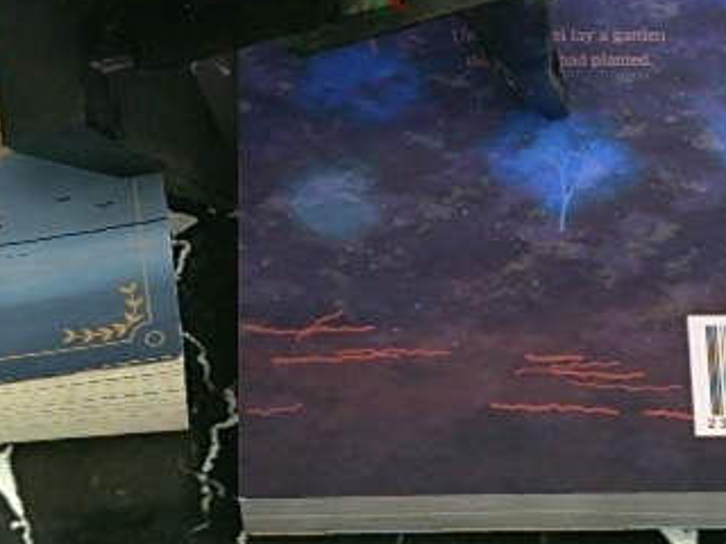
**Is the spot at pixel (620, 427) less than 1100 millimeters out from the lens? Yes or no?**
yes

**Is the separation between the spot at pixel (661, 5) and the camera under 2000 millimeters? Yes or no?**
yes

**How far are the spot at pixel (620, 427) and the spot at pixel (661, 5) from each other?**
about 117 millimeters

